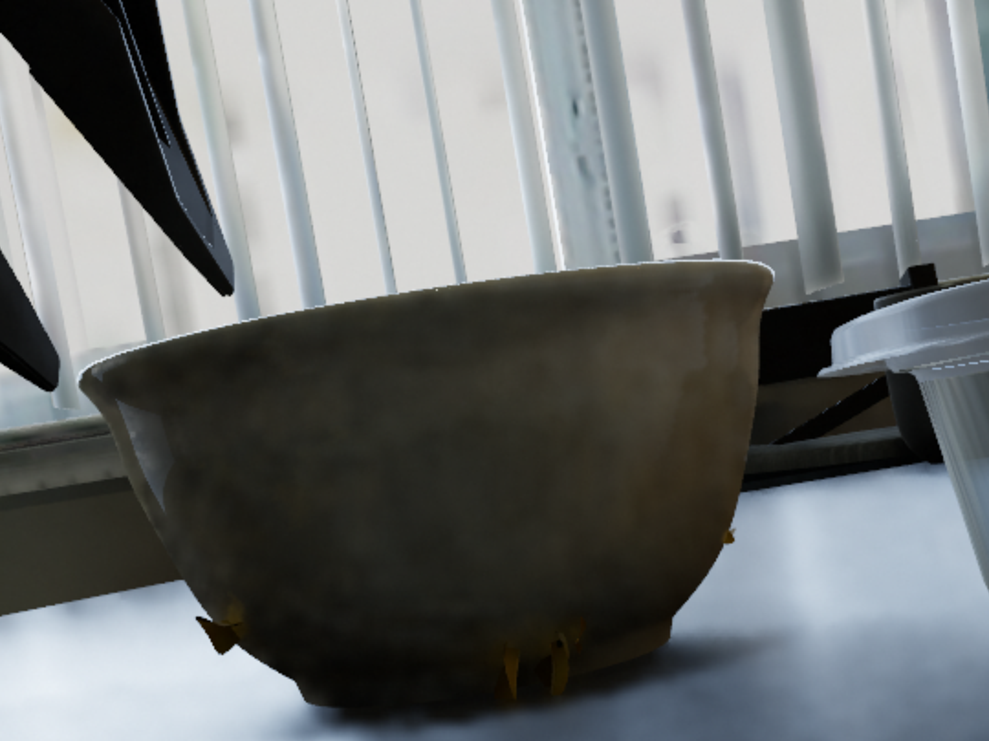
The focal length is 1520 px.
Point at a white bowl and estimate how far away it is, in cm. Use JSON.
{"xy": [295, 496], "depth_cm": 29.7}
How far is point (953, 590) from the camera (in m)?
0.371
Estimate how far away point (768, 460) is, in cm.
98.5
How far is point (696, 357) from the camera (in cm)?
31.3
